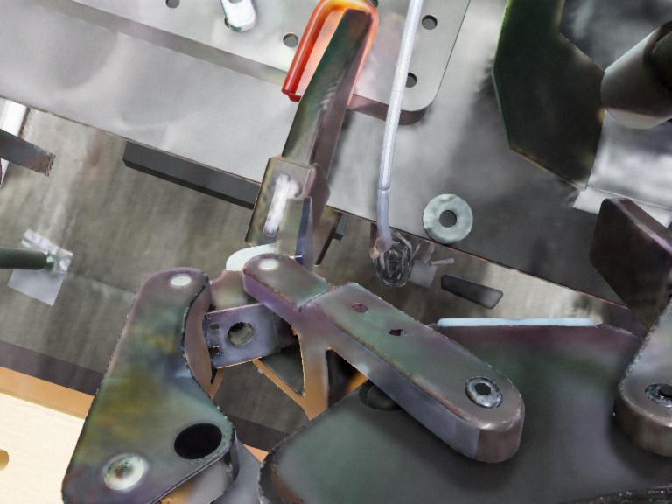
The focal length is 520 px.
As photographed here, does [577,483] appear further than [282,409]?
No

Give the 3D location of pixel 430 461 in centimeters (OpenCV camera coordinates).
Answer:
(1.3, 2.9, 7.2)

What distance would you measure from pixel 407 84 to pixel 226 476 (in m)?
0.180

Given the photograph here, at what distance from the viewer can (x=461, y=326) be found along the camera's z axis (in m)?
0.096

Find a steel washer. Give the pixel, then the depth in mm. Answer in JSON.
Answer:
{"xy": [441, 236], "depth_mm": 220}

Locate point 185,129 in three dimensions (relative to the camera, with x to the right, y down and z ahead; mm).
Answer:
(-65, -53, 226)

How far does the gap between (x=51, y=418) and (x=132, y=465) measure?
0.161m

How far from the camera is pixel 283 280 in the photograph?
10.7 centimetres

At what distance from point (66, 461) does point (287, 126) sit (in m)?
0.160

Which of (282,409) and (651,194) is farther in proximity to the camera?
(282,409)

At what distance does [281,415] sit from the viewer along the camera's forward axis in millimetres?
1049

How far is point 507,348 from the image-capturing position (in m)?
0.091

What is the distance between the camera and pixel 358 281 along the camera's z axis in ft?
3.486

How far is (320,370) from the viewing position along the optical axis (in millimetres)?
98

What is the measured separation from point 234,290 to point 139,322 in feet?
0.078

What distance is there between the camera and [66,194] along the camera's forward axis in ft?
3.531

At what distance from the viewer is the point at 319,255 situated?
259 mm

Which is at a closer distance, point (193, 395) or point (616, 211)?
point (193, 395)

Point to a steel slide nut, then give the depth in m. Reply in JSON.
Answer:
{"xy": [246, 11], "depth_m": 0.210}
